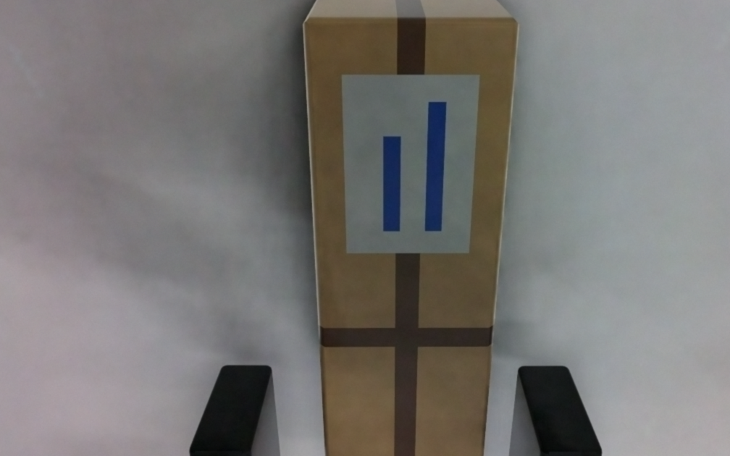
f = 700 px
The camera sees the parcel @ (409, 222) at a depth of 8.4 cm.
The direct distance between point (268, 394) and the parcel @ (409, 222) works out to 3.6 cm.
From the viewpoint of this photo, point (259, 161) is 10.6 cm away.
The scene depth at point (634, 35) is 9.6 cm.
The Euclidean distance from point (604, 150) to point (259, 161) measures 5.2 cm.
The estimated depth of point (298, 47) from the camera is 9.8 cm.
